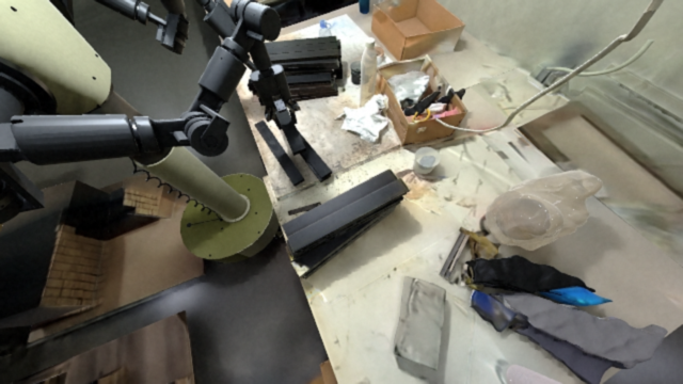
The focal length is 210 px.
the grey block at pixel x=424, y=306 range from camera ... 58.0 cm
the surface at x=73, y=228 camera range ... 142.7 cm
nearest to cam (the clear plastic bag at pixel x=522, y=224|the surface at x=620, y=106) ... The clear plastic bag at pixel x=522, y=224
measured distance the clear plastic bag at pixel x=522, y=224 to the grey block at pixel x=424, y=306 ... 34.8 cm
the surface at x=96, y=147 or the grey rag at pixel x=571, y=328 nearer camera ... The surface at x=96, y=147
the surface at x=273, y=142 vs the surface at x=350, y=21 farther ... The surface at x=350, y=21
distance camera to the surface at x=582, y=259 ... 65.6 cm
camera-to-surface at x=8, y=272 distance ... 125.5 cm
